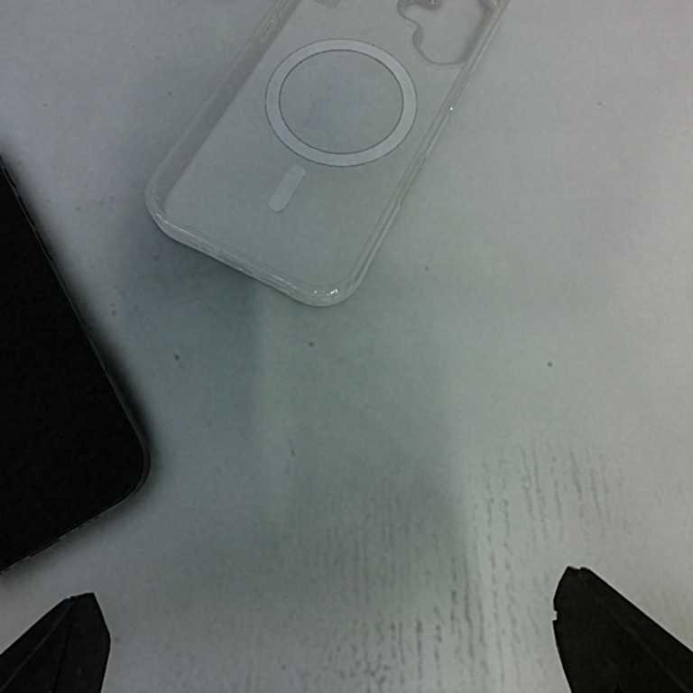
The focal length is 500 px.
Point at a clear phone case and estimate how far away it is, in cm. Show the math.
Location: (288, 143)
Opposite edges: (233, 60), (424, 164)
Span in pixels = √((424 − 233)² + (164 − 60)²) = 217 px
Physical span ≈ 7.7 cm
Depth = focal length × physical span ÷ span in pixels = 500 × 7.7 ÷ 217 = 17.7 cm
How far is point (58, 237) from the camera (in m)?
0.168
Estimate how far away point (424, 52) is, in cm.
19.4
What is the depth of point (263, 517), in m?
0.150
